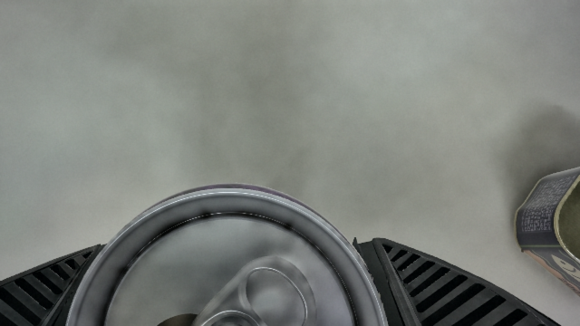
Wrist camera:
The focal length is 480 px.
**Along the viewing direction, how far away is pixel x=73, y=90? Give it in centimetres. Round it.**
27 centimetres from the camera.

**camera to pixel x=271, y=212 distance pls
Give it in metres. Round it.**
0.09 metres, roughly.

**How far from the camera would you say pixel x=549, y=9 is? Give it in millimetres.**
About 297 millimetres.

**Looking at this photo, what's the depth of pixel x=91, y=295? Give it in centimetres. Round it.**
Somewhere near 8 centimetres.

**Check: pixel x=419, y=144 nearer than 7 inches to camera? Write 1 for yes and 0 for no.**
0

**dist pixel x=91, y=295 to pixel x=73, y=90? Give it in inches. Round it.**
Somewhere around 9 inches.

